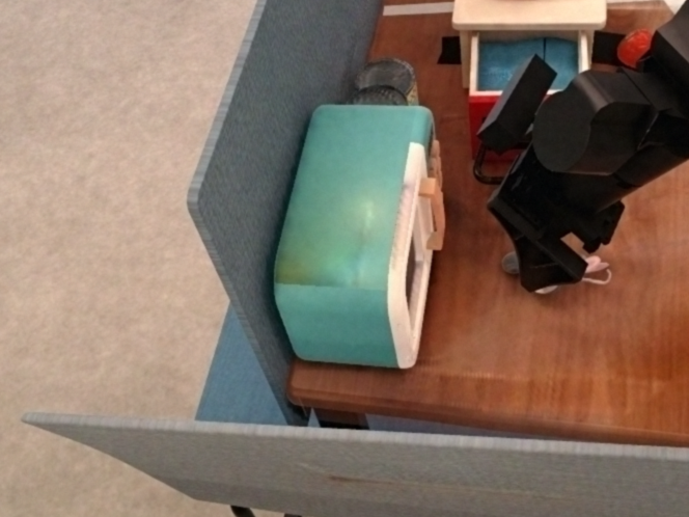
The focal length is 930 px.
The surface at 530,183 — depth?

It's roughly 74.8 cm from the lens.

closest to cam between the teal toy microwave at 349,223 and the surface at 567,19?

Should be the teal toy microwave at 349,223.

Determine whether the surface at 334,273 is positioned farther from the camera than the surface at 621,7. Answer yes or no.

no

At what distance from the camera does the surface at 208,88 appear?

207.2 cm.

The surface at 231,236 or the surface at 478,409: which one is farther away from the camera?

The surface at 478,409 is the farther one.

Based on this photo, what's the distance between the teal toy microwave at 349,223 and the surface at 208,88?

Just about 138.5 cm.

